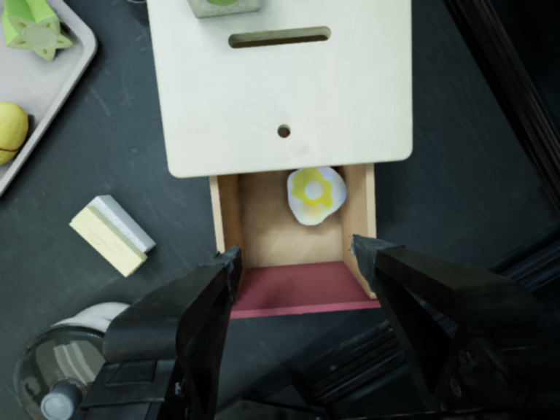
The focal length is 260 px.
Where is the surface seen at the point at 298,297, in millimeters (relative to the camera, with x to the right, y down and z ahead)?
(14, 65, 194)

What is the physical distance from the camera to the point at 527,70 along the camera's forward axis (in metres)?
0.25

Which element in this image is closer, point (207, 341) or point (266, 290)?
point (207, 341)

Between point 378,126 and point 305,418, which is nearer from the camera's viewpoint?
point 378,126

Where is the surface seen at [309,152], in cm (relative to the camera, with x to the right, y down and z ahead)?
(1.8, -3.5, 15.7)

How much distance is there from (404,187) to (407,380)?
22.2 centimetres

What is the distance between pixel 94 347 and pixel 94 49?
26.9 centimetres

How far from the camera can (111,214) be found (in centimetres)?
25.5

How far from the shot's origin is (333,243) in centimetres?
26.1

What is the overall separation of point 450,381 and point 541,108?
0.29 metres

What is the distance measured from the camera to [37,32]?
0.22m

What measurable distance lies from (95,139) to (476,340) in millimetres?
329

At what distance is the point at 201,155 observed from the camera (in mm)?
157

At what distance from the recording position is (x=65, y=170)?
269mm

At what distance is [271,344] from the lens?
29.2 cm

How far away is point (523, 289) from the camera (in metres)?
0.07

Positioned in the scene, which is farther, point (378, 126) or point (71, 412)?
point (71, 412)

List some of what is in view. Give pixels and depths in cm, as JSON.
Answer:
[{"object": "yellow block", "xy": [118, 253], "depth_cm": 24.9}, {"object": "green toy vegetable", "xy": [37, 33], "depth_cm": 22.5}, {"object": "toy fried egg", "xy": [317, 184], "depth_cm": 22.9}]
